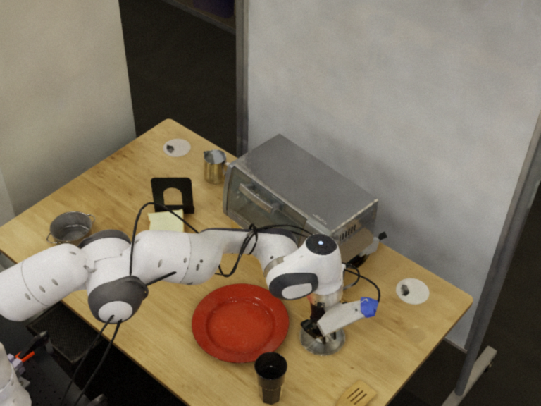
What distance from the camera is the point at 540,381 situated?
287.1 centimetres

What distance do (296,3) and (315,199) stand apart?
0.631 meters

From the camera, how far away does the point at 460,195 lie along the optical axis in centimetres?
224.1

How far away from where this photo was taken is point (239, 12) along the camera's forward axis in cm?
244.1

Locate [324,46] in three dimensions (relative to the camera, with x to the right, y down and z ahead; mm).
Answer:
(161, -465, 2295)

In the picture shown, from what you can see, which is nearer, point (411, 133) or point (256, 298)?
point (256, 298)

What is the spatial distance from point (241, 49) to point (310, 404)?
1.206m

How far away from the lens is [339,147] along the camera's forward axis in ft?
8.137

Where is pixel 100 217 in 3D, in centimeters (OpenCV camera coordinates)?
(-51.5, 4.4, 233.2)

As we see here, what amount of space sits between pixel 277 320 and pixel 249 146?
0.916 meters

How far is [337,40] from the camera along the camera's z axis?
224.8 cm

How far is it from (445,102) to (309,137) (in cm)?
57.0

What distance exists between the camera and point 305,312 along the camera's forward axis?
2.083 meters

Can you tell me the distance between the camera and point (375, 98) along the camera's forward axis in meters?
2.266

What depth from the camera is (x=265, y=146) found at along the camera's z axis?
219.9 cm

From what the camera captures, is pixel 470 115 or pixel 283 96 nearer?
pixel 470 115

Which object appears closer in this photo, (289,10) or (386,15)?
(386,15)
